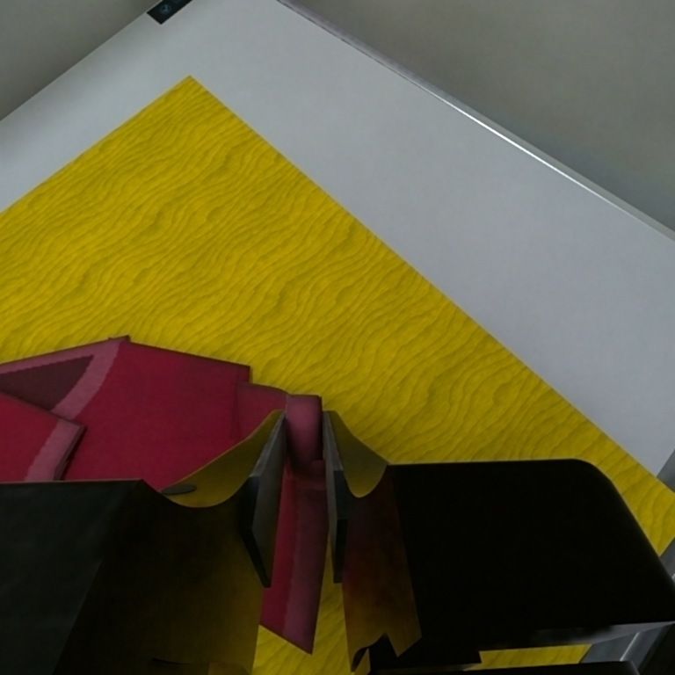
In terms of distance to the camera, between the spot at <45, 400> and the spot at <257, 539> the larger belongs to the spot at <45, 400>.
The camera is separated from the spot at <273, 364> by 8 inches.
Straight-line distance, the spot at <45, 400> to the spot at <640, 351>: 17 inches.
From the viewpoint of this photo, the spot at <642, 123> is 12 inches away.
